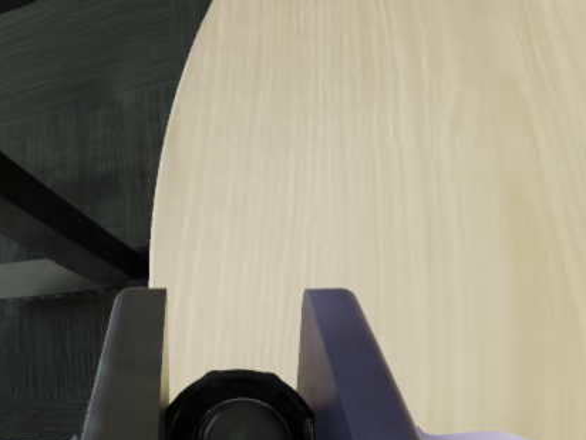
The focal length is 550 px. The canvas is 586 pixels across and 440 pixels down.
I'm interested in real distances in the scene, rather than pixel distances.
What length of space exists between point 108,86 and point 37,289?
0.47m

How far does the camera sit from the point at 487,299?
0.24 m

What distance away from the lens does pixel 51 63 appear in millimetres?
1158

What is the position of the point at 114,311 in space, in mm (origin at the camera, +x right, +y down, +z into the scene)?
(-20, 11, 60)

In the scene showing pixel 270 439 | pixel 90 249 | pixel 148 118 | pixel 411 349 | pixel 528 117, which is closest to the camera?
pixel 270 439

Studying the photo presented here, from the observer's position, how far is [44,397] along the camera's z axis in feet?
3.04

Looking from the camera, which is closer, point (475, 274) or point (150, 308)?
point (150, 308)

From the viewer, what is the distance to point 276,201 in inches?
10.31

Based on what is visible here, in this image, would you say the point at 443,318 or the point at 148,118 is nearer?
the point at 443,318

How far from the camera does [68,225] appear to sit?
67.1 centimetres

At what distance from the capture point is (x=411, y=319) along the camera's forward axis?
239mm

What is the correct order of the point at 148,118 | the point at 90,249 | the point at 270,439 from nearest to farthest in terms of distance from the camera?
the point at 270,439 → the point at 90,249 → the point at 148,118

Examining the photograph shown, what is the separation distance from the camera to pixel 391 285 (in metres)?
0.24

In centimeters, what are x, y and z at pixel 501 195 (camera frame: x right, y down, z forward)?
(9.9, -1.0, 25.0)

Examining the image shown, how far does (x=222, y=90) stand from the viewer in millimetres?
283

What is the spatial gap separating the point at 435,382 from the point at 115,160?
37.29 inches

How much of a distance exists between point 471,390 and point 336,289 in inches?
7.34

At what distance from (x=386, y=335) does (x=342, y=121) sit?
105 mm

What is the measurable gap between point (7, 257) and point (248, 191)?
944 mm

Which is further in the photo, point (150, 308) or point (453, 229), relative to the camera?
point (453, 229)

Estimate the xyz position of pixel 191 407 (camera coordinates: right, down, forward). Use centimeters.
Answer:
(-1.1, 2.2, 6.1)

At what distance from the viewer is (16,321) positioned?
979 mm

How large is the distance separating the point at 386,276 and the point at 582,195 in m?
0.10
